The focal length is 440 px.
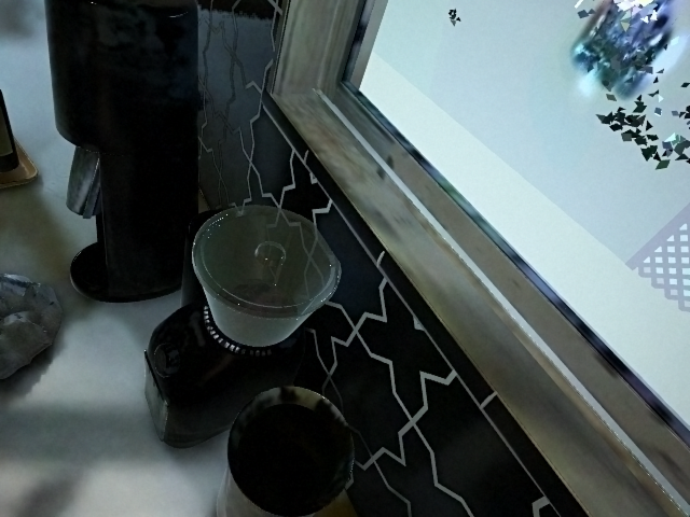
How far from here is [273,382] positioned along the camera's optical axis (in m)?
0.546

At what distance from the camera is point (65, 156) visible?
2.779ft

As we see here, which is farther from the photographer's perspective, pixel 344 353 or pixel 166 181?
pixel 166 181

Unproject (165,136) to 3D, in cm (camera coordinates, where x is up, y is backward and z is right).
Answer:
(14.0, -49.9, -20.6)

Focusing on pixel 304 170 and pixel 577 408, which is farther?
pixel 304 170

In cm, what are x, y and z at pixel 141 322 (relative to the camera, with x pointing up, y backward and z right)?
(-9.6, -65.0, -30.3)

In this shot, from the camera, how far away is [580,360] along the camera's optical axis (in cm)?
33.4

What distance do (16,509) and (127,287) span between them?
0.946ft

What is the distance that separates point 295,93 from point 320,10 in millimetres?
103

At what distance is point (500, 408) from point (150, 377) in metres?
0.404

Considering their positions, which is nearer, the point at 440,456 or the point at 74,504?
the point at 440,456

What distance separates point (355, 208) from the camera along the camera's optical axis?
0.438 metres

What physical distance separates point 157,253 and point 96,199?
0.346 feet

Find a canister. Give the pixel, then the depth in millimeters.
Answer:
(283, 473), 554 millimeters

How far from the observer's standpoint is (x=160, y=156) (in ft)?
1.684

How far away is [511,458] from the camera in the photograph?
326 mm

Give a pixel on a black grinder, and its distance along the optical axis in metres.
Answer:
(264, 339), 0.470 metres

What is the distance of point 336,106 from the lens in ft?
1.793

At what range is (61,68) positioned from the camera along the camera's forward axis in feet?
1.408
